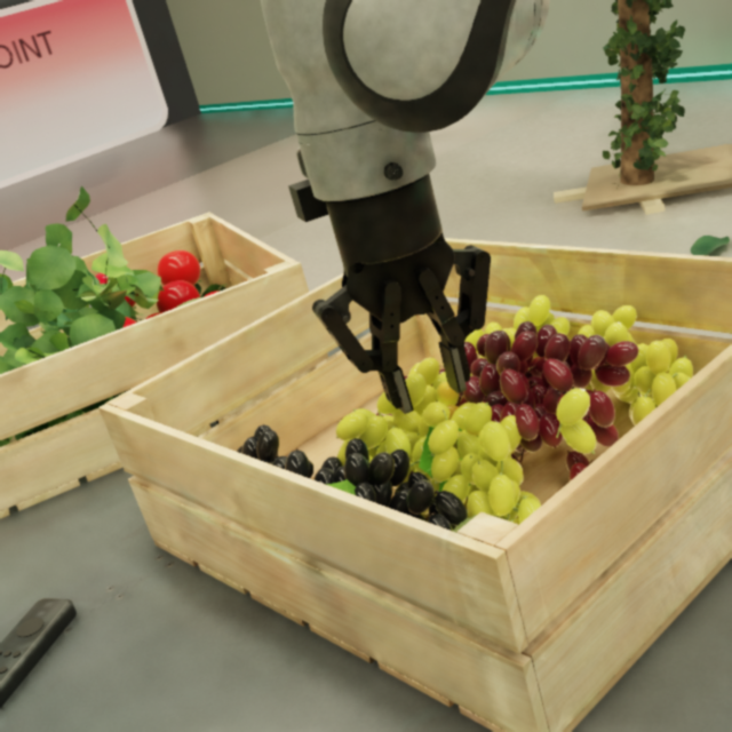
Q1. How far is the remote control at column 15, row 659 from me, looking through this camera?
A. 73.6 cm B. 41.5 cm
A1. A

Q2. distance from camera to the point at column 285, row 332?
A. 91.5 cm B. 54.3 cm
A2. A

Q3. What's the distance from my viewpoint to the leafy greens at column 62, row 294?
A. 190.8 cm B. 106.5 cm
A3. B

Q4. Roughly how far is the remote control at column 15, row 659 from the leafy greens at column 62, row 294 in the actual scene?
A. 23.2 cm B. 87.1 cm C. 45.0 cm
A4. C

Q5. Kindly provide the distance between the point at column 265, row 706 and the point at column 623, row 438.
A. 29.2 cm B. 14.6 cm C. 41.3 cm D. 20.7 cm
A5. A

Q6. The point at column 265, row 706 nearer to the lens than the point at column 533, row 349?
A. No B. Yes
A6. B

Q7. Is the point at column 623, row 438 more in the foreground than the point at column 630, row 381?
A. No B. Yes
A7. B

